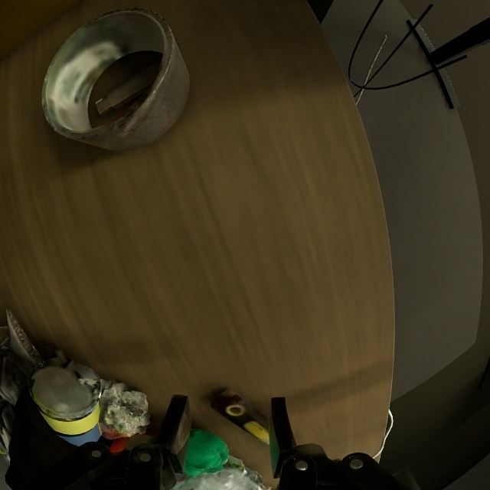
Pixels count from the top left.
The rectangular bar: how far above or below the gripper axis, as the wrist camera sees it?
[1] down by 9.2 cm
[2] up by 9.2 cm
[1]
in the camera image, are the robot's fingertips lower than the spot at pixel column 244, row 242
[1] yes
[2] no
[1]
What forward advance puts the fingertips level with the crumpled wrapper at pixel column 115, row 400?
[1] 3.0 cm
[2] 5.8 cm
[2]
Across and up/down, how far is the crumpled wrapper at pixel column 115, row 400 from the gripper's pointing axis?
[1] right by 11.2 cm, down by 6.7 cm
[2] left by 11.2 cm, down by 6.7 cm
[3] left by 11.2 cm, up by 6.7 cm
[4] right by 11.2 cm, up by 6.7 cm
[2]
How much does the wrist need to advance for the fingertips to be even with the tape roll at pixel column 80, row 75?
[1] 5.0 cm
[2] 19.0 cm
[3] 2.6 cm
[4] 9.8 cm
[3]
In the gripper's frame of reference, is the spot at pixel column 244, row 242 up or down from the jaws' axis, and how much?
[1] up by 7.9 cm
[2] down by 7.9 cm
[1]
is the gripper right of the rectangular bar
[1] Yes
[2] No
[2]
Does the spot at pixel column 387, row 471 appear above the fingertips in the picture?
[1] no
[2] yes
[1]
